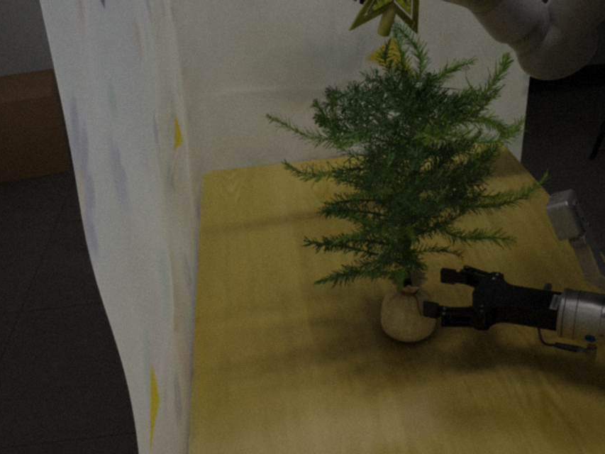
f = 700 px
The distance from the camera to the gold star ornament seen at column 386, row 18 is 81.2 cm.
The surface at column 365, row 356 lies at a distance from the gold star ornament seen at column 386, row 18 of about 40.9 cm.
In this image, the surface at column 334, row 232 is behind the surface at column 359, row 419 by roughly 35.8 cm.
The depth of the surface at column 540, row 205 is 117.9 cm.
